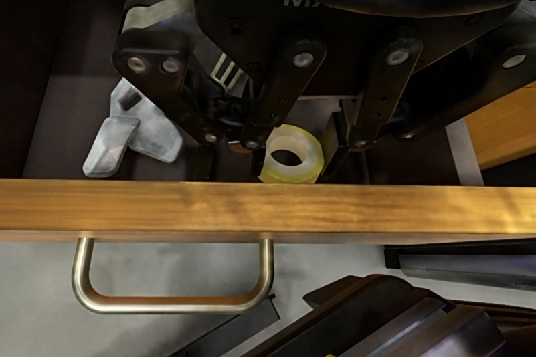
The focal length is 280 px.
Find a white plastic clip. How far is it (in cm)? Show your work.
Pixel: (163, 146)
Opposite edges: (101, 125), (180, 156)
Span in pixels = sqrt((180 - 101)**2 + (156 - 125)**2) = 85 px
True span ~ 6.0 cm
Depth = focal length * true span / span in pixels = 280 * 6.0 / 85 = 19.8 cm
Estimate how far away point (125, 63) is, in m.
0.081
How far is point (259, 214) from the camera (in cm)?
10.6
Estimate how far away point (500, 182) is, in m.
0.519
